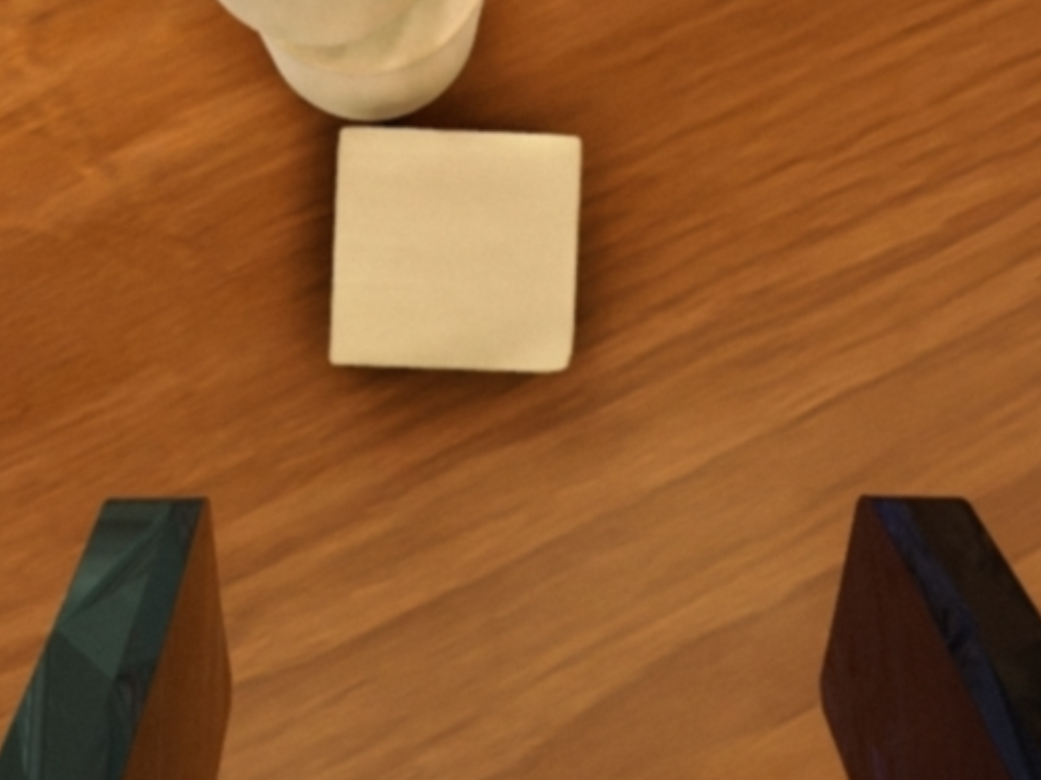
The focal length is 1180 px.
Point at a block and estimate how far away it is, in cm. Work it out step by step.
Location: (409, 238)
Endpoints: (335, 244), (576, 254)
Span in the image = sqrt((576 - 335)^2 + (254 - 244)^2) = 241 px
Physical span ≈ 2.9 cm
Distance = focal length * physical span / span in the image = 1180 * 2.9 / 241 = 14.2 cm
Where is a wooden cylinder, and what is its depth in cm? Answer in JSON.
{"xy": [393, 84], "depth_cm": 13.6}
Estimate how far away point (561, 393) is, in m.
0.160
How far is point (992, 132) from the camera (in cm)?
16.0
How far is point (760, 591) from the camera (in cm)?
16.0
